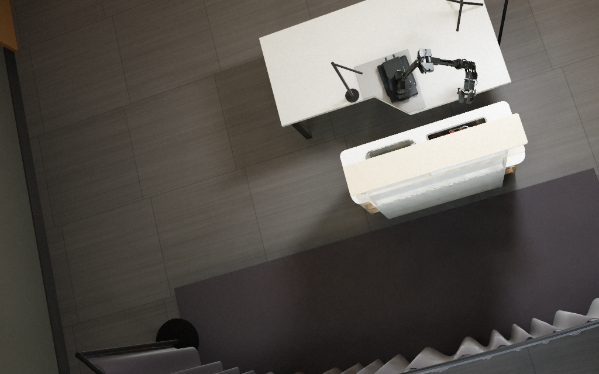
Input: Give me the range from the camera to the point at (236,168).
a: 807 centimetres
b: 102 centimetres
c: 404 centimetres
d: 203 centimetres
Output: c
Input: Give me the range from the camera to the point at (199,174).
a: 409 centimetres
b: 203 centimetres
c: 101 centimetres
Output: a
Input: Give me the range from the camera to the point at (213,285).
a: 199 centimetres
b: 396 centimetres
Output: b
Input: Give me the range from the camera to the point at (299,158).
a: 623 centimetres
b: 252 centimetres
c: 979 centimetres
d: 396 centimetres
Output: d
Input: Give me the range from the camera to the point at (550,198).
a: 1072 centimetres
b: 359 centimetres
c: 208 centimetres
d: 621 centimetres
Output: b
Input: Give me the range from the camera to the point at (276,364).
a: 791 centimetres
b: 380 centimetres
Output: b
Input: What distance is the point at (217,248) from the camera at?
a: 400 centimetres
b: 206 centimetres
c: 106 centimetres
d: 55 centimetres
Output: a
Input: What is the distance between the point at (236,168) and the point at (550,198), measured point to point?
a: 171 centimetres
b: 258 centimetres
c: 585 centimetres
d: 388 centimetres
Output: a
